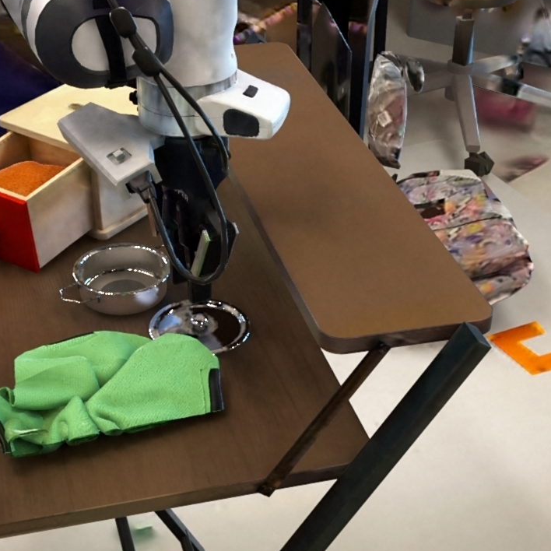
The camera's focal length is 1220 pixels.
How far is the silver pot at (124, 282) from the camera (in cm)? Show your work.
Physical span ≈ 9.3 cm
Edges: (74, 276), (166, 281)
Span in pixels = √((166 - 74)² + (281 - 276)²) = 92 px
Depth = focal length × physical span / span in pixels = 1220 × 9.3 / 92 = 123.3 cm
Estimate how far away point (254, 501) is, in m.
2.03
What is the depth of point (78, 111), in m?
1.08
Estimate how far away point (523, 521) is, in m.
1.98
